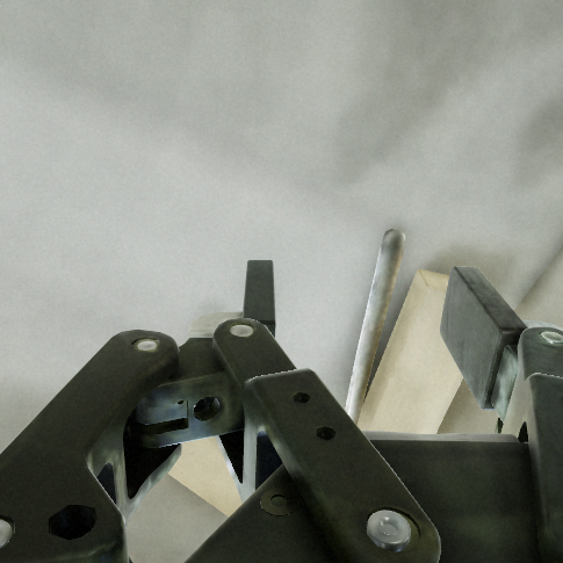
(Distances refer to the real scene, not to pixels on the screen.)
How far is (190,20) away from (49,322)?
0.113m

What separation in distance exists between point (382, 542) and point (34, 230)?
167 mm

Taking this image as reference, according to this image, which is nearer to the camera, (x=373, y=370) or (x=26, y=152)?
(x=26, y=152)

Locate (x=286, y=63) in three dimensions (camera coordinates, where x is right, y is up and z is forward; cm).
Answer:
(0.1, 6.3, 18.0)

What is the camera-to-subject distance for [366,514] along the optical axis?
73 mm

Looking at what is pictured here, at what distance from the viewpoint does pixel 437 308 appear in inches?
7.90

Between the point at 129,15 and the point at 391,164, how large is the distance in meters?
0.089

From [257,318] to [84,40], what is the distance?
10.2cm

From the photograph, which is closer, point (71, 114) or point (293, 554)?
point (293, 554)

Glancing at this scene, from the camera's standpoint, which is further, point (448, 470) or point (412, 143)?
point (412, 143)

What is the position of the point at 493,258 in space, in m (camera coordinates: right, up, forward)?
(0.073, 0.008, 0.210)

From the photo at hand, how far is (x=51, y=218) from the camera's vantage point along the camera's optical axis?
0.198 m

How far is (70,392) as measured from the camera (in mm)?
99

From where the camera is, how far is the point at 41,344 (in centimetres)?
21.9

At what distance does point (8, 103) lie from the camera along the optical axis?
7.15 inches

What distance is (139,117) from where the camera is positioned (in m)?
0.185

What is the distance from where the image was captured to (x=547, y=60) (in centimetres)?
18.2
